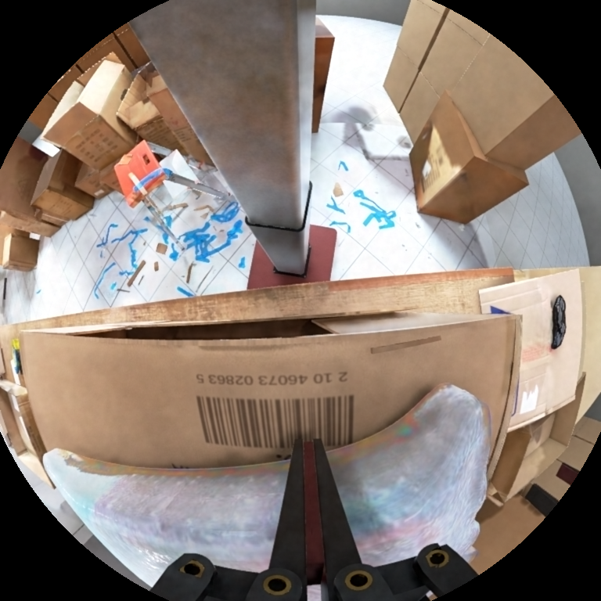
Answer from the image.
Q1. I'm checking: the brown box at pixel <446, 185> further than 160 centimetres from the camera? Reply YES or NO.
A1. NO

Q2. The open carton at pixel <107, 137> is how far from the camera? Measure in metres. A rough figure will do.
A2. Approximately 0.73 metres.

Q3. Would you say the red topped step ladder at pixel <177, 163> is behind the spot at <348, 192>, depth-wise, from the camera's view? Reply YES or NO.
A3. NO

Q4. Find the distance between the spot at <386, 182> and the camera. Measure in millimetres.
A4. 1338 millimetres or so.

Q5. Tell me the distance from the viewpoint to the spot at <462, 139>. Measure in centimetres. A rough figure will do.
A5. About 69 centimetres from the camera.

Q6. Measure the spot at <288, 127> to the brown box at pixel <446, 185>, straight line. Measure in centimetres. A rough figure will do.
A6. Around 117 centimetres.

